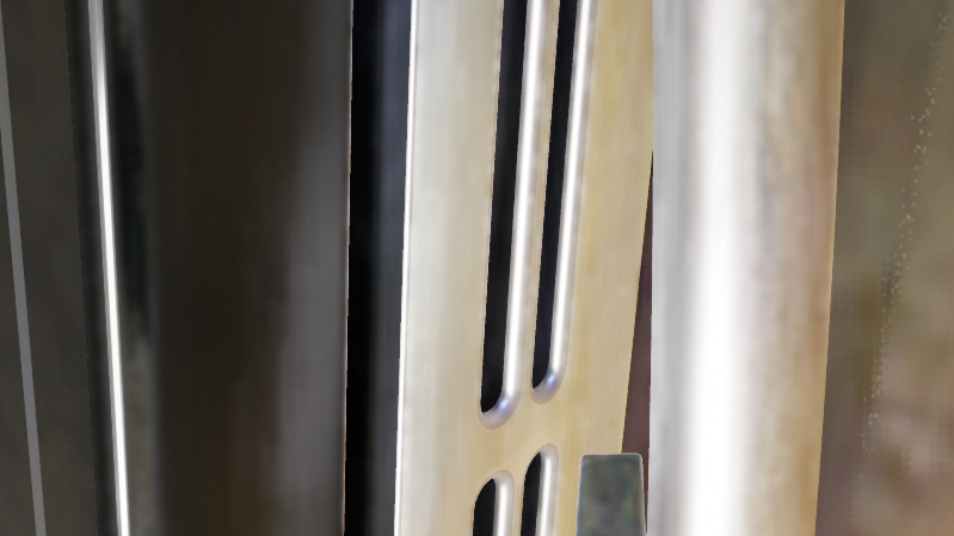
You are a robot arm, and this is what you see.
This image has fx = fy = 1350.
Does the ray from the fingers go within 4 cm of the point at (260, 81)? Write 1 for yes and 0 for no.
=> 0
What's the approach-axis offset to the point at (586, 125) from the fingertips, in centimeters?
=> It's 8.4 cm.
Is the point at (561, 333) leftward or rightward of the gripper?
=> Looks like left.
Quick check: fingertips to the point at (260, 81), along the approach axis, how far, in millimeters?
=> The point at (260, 81): 19 mm.
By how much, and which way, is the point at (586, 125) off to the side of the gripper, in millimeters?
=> Roughly 36 mm left for the point at (586, 125).
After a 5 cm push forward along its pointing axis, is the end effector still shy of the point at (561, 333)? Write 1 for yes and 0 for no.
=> 1
